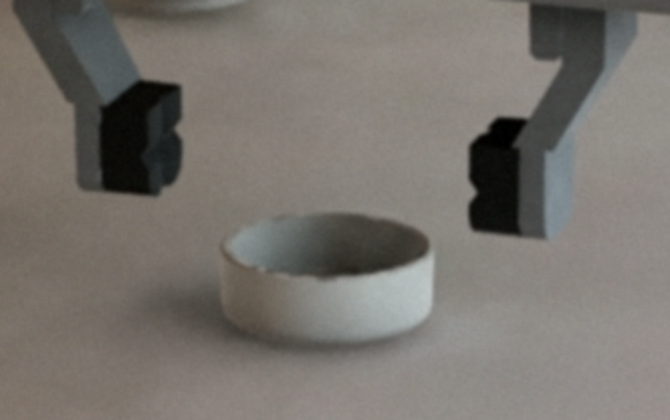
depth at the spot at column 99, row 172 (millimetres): 951
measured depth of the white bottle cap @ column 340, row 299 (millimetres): 931
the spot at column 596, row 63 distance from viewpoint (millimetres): 910
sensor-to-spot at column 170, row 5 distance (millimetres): 1136
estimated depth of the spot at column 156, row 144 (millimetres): 954
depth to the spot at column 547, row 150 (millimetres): 920
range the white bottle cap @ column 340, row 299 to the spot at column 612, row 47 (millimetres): 67
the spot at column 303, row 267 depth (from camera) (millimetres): 967
